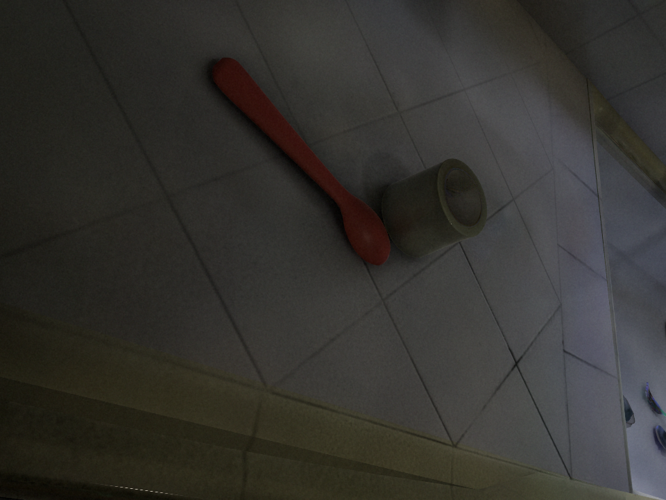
Tell me whether the point at column 104, row 200 is closer to the camera than the point at column 440, row 181.
a: No
b: Yes
-> b
Out of the point at column 386, row 255 and the point at column 442, row 137, which one is the farther away?
a: the point at column 386, row 255
b: the point at column 442, row 137
-> b
How far from the camera would you say the spoon near column 353, row 210 is?
a: 73.8 centimetres
b: 37.9 centimetres
c: 19.4 centimetres
d: 143.9 centimetres
-> b
So how far away from us is the point at column 337, row 107 in this picture?
a: 41.2 centimetres
b: 19.1 centimetres
c: 8.9 centimetres
-> a
Is the point at column 125, row 98 farther from the camera than the point at column 409, row 303, or is it the other way around?
a: the point at column 409, row 303
b: the point at column 125, row 98
-> a
